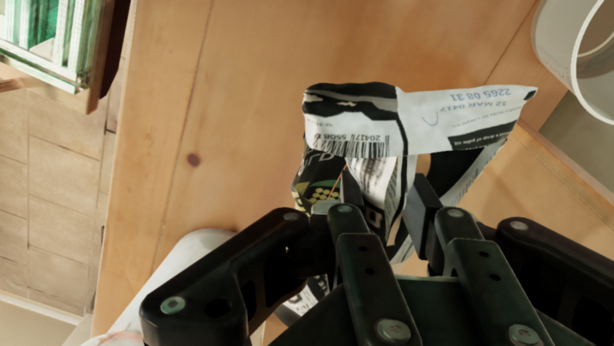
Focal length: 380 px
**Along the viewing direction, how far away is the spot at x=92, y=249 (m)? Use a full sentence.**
From the viewpoint of this photo, the spot at x=92, y=249 is 1.824 meters away.

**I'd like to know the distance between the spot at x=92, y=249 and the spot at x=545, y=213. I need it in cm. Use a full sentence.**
The direct distance between the spot at x=92, y=249 and the spot at x=545, y=213 works out to 199.0 centimeters.

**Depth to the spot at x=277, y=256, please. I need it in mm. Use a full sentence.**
From where the picture was taken, the spot at x=277, y=256 is about 134 millimeters away.

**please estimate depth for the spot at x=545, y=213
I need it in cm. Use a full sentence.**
From where the picture was taken, the spot at x=545, y=213 is about 27.0 centimeters away.

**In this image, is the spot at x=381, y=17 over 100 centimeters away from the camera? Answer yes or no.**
no

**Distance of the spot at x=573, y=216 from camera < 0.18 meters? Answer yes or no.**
no

